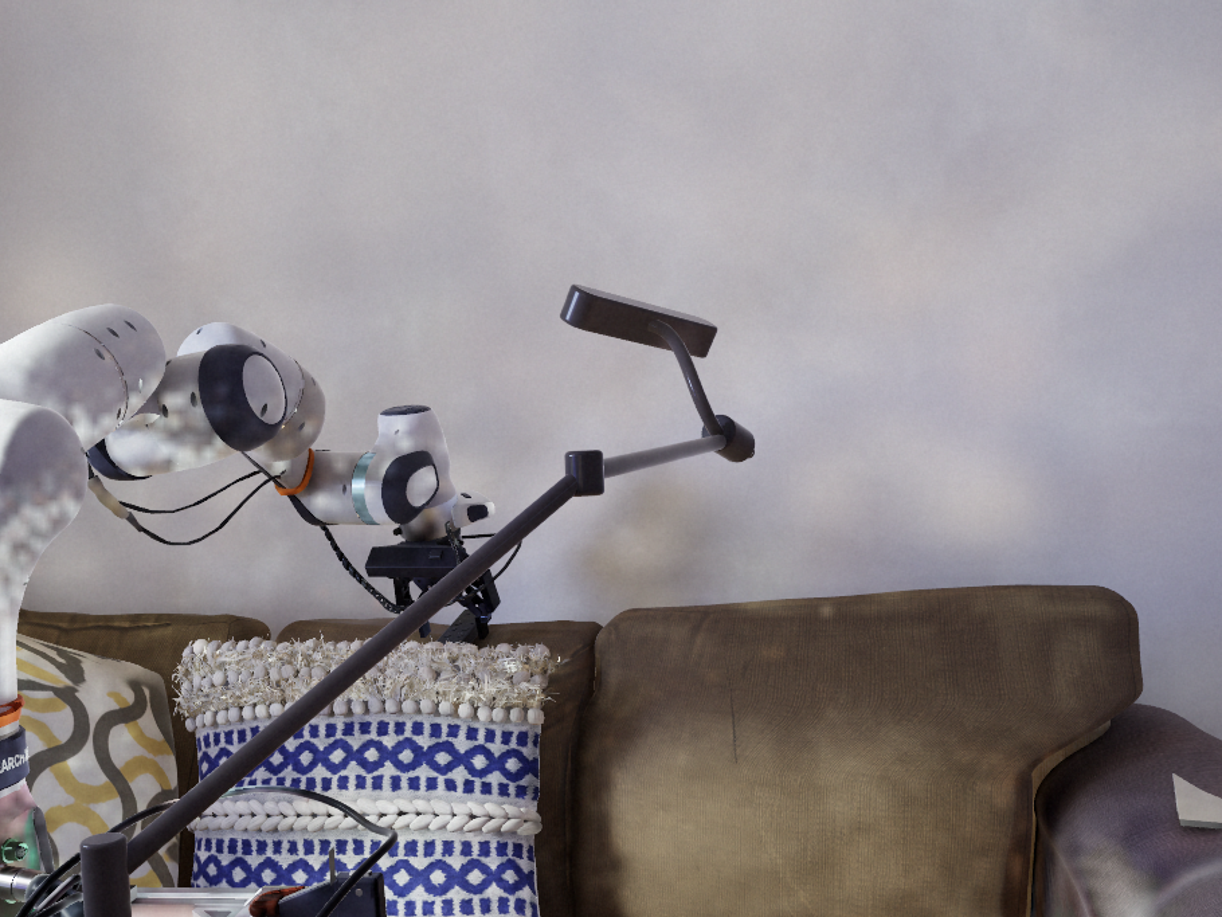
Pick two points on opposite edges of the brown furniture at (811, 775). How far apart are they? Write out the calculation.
Real size ~ 55.4 cm
Edges: (574, 771), (1032, 780)
Size in pixels = sqrt((1032 - 574)**2 + (780 - 771)**2) = 458 px
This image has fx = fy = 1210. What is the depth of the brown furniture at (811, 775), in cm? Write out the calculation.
Depth = focal length * real size / size in pixels = 1210 * 55.4 / 458 = 146.4 cm
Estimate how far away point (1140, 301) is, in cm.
171.7
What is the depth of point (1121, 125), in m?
1.708
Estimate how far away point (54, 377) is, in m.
0.973
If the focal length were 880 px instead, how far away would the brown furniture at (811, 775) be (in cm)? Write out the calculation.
Depth = focal length * real size / size in pixels = 880 * 55.4 / 458 = 106.4 cm
